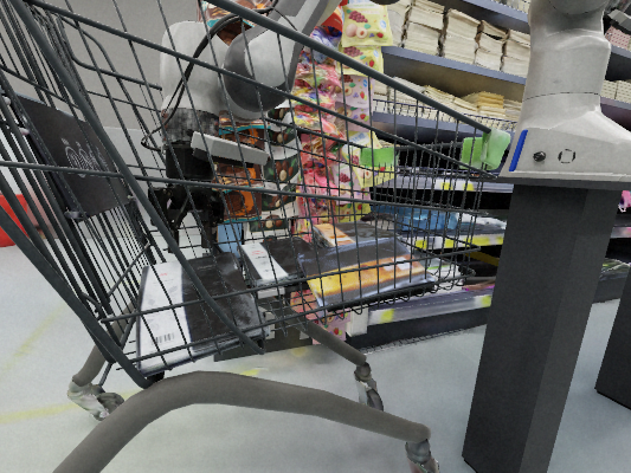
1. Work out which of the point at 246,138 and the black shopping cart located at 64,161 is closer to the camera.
The black shopping cart located at 64,161.
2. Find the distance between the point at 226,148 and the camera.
About 16.9 inches.
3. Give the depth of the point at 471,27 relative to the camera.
About 41.8 inches.
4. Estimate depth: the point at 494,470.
About 25.5 inches.
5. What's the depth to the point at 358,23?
About 33.0 inches.
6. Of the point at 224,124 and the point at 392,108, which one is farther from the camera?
The point at 392,108.
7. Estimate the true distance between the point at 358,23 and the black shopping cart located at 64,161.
About 32.1 inches.
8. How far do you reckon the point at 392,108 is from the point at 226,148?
About 30.3 inches.
